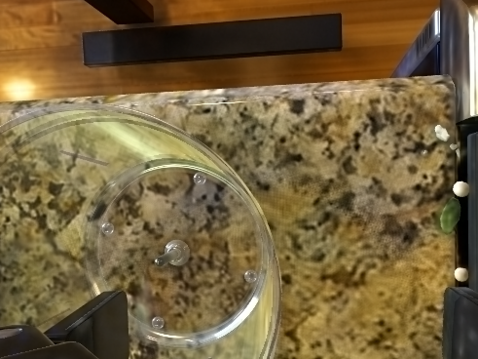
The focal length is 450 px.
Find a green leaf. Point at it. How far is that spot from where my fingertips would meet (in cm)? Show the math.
Where the fingertips would meet: pixel (284, 309), depth ~ 13.7 cm
Green leaf: pixel (446, 218), depth ~ 24.3 cm
Forward = object depth - fingertip depth = 24.3 - 13.7 = 10.6 cm
Right of the fingertips ~ 9.0 cm
Down from the fingertips ~ -2.7 cm
Distance = sqrt(forward**2 + right**2 + down**2) = sqrt(10.6**2 + 9.0**2 + (-2.7)**2) = 14.2 cm
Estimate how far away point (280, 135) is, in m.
0.251
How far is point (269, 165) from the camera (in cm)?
25.3
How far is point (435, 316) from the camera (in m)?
0.251
